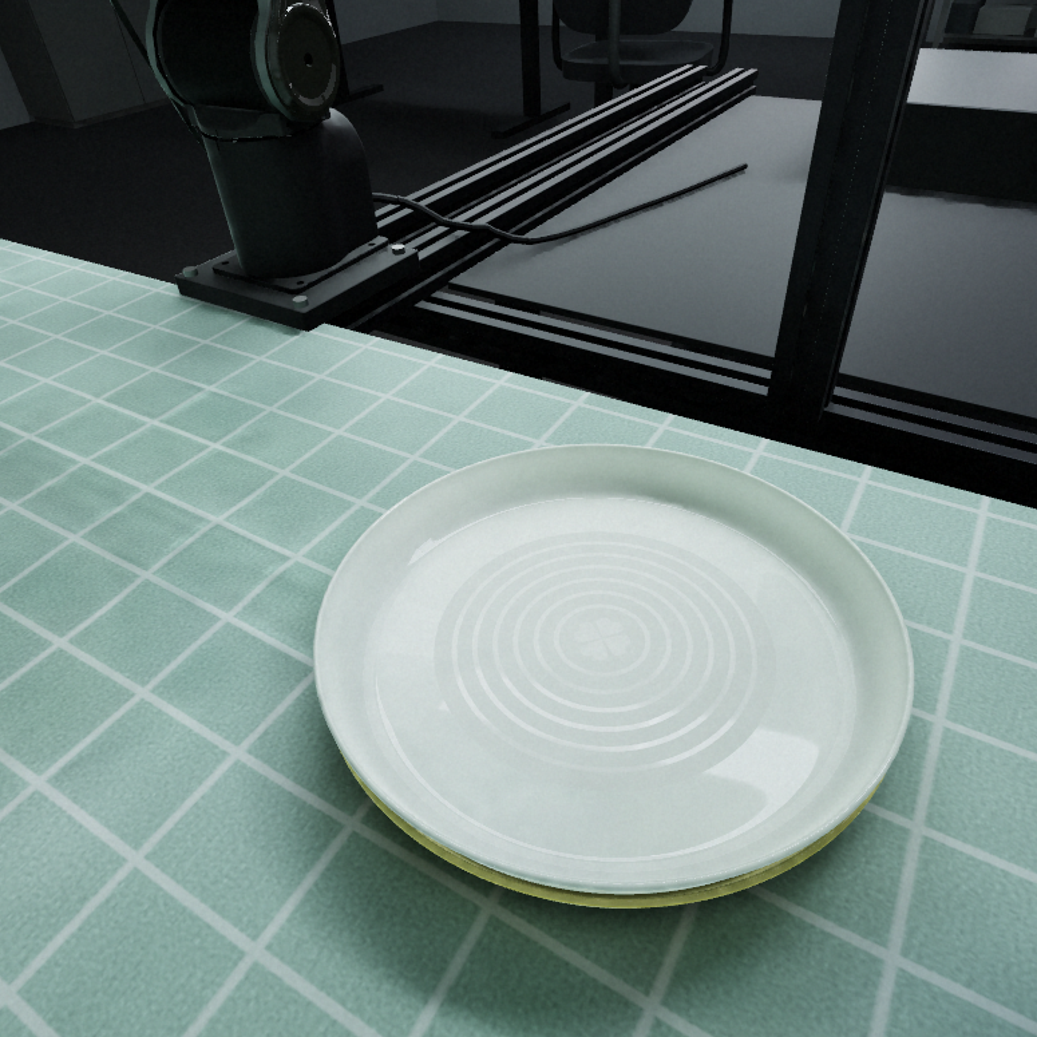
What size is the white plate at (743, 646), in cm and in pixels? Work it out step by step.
Physical span ≈ 18.0 cm
Edge pixels: (313, 669), (913, 669)
Apparent span = 913 − 313 = 600 px
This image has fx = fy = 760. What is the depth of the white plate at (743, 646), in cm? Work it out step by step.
Distance = focal length × physical span ÷ apparent span = 760 × 18.0 ÷ 600 = 22.8 cm
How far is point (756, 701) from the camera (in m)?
0.232
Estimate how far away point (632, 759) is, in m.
0.218
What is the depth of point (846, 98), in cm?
32.5
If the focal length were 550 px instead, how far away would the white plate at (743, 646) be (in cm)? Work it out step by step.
Distance = focal length × physical span ÷ apparent span = 550 × 18.0 ÷ 600 = 16.5 cm
